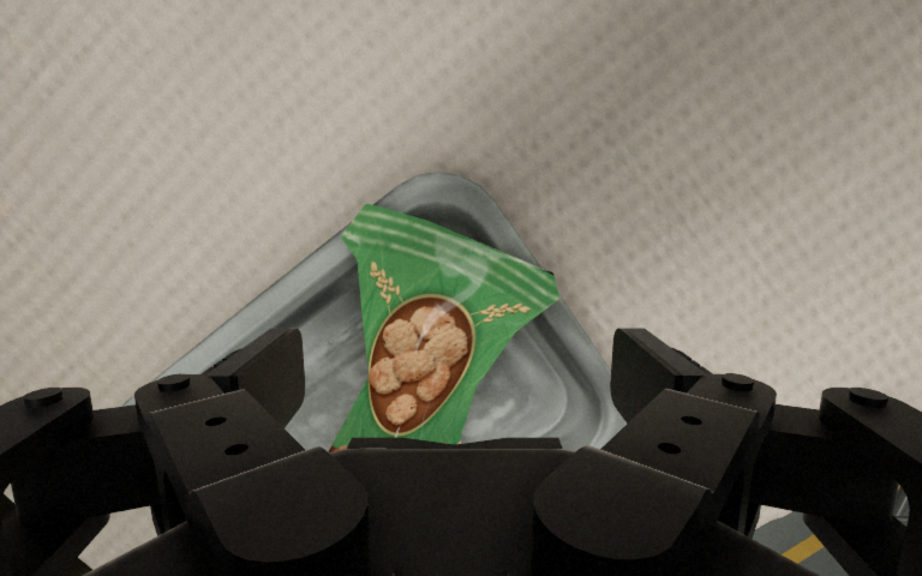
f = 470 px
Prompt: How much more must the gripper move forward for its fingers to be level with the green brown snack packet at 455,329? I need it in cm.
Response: 10.2 cm

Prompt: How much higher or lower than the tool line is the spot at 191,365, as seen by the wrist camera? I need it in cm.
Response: Down by 4.7 cm

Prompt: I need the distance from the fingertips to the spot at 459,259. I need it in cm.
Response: 11.1 cm

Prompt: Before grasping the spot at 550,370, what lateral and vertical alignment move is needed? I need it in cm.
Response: Right by 5.4 cm, down by 5.7 cm

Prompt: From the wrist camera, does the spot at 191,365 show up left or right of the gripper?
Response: Left

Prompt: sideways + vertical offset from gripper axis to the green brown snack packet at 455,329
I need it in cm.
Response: Left by 0.2 cm, down by 2.2 cm

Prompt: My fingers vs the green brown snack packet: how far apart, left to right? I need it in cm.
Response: Left by 0.2 cm

